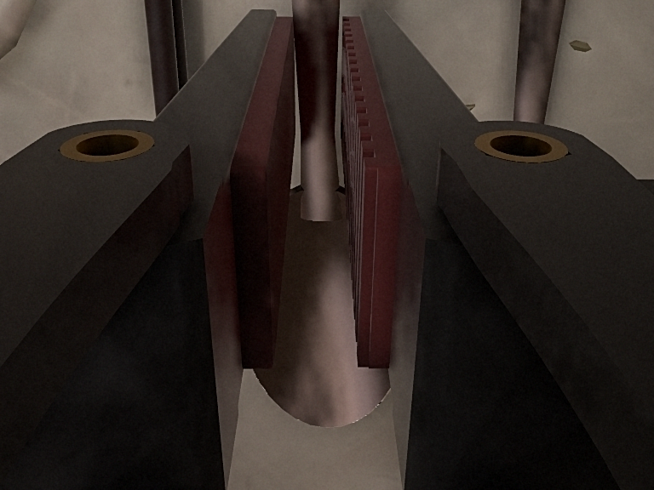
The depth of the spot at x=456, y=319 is 46 mm.
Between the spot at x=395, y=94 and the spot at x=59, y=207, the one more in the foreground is the spot at x=59, y=207.
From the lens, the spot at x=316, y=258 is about 142 mm away.
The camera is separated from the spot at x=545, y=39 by 130 mm.
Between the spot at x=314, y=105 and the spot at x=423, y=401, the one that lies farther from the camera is the spot at x=314, y=105.
